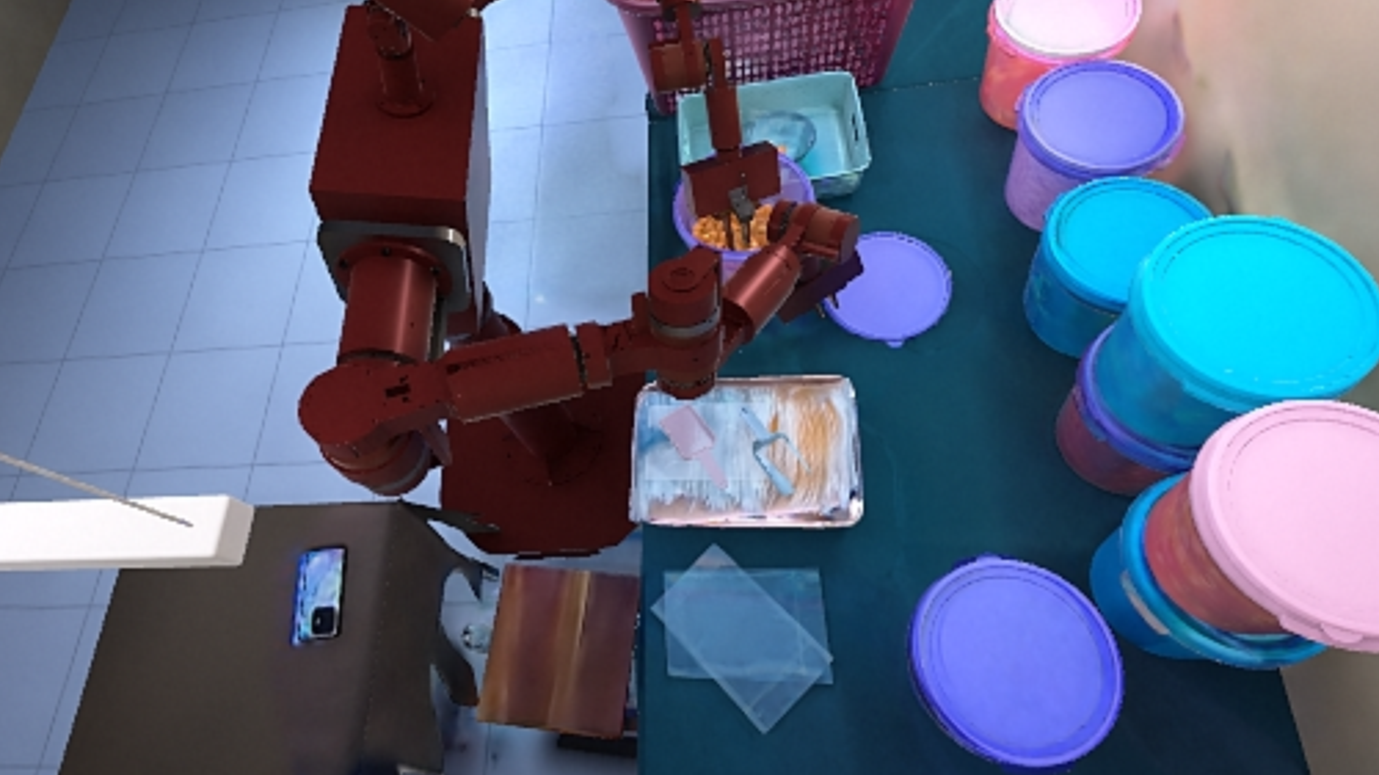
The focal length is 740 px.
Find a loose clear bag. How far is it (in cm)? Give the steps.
Pixel: (732, 638)
Endpoints: (681, 579), (799, 697)
Span in pixels = √((799 - 681)² + (697 - 579)²) = 167 px
Real span ≈ 22.3 cm
Distance = focal length × real span / span in pixels = 740 × 22.3 / 167 = 98.8 cm
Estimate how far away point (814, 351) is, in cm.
121.1
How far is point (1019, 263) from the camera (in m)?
1.217
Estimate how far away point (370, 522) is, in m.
1.384
